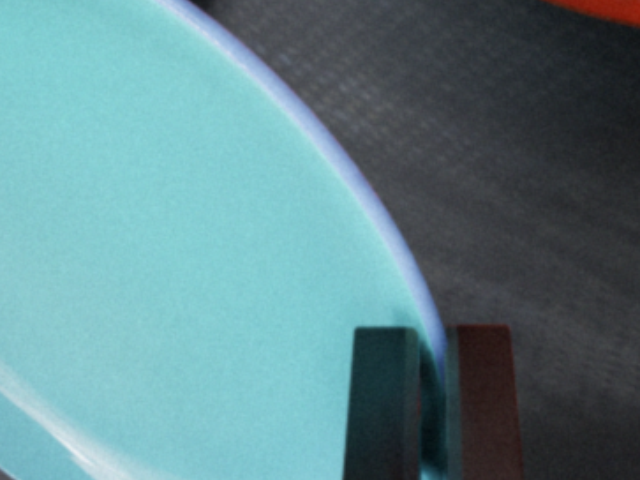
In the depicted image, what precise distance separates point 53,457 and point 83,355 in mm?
22

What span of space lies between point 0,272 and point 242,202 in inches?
1.94

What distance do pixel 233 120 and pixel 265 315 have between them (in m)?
0.027

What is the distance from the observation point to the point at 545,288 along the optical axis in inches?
9.55

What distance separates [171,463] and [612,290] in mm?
118

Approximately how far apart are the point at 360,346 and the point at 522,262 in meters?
0.142

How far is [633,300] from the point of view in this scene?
234 mm

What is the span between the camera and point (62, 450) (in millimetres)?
167

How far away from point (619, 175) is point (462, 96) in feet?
0.121

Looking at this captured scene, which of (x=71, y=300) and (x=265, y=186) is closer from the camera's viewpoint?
(x=265, y=186)

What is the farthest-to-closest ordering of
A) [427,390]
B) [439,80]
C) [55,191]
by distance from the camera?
[439,80] > [55,191] > [427,390]

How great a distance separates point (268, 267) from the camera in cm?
12.3

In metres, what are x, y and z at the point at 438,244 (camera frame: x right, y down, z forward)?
(0.028, 0.001, 0.248)

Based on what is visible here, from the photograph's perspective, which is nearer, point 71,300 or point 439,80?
point 71,300

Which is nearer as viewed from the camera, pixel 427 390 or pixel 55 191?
pixel 427 390

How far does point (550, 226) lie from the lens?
0.233 meters

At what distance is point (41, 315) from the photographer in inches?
6.04

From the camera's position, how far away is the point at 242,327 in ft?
0.434

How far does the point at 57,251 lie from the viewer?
0.143 meters

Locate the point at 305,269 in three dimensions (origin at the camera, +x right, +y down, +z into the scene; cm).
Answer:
(-0.2, 0.3, 12.0)

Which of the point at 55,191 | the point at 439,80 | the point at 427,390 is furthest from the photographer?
the point at 439,80

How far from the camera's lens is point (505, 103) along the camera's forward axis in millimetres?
221

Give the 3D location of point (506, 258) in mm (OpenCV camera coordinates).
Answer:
(43, 4, 242)
